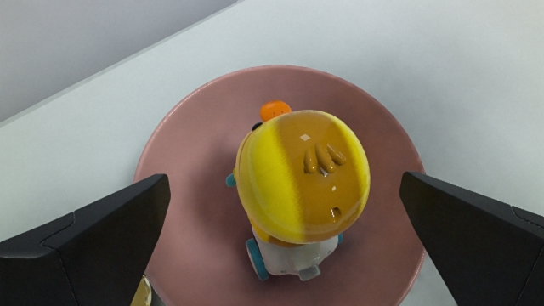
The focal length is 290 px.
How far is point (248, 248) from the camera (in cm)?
17.2
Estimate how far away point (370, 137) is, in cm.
18.2
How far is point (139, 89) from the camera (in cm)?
25.5
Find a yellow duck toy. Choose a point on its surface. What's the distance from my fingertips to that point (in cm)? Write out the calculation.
Where the fingertips would meet: pixel (286, 186), depth ≈ 11.0 cm
Yellow duck toy: pixel (294, 208), depth ≈ 9.3 cm
Forward = object depth - fingertip depth = 9.3 - 11.0 = -1.7 cm
Right of the fingertips ≈ 0.2 cm
Down from the fingertips ≈ 0.5 cm
Straight-line distance = √(forward² + right² + down²) = √((-1.7)² + 0.2² + 0.5²) = 1.8 cm
